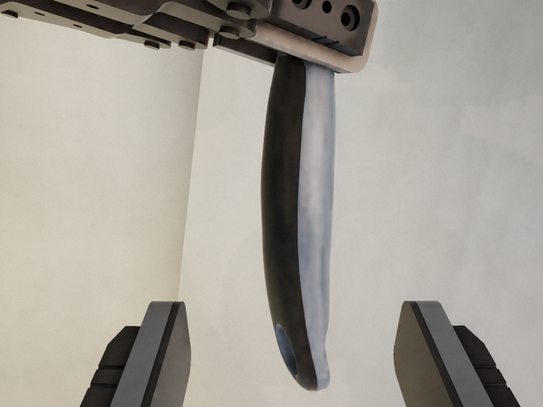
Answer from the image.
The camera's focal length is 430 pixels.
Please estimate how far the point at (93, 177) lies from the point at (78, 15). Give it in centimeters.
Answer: 29.0cm
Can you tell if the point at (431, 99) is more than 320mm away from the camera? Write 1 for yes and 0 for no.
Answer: 0
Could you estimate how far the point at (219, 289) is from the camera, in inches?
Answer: 14.5in
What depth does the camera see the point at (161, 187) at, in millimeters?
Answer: 413mm
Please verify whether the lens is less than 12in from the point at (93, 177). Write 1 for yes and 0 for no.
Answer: 0
